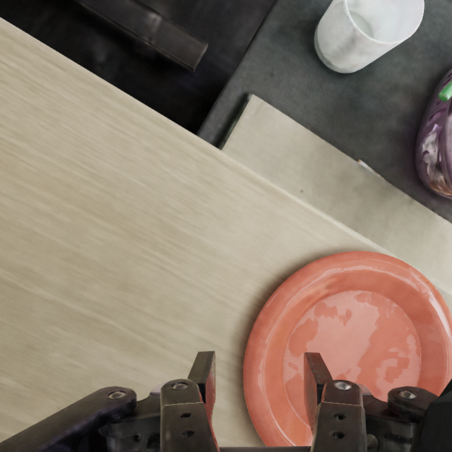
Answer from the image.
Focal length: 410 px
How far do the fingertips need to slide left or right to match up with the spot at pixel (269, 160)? Taken left-right from the claw, the spot at pixel (269, 160) is located 15 millimetres to the right.
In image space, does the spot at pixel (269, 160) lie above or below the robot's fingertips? The spot at pixel (269, 160) appears above the robot's fingertips in the picture.
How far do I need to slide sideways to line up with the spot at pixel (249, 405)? The lateral move that lines the hand up with the spot at pixel (249, 405) is 4 millimetres to the left.
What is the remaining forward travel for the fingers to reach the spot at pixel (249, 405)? Ignoring sideways offset, the spot at pixel (249, 405) is ahead of the fingertips along the gripper's axis by 50 millimetres.
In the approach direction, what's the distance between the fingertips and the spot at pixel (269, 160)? Along the tool axis, the spot at pixel (269, 160) sits beyond the tool tip by 233 millimetres.
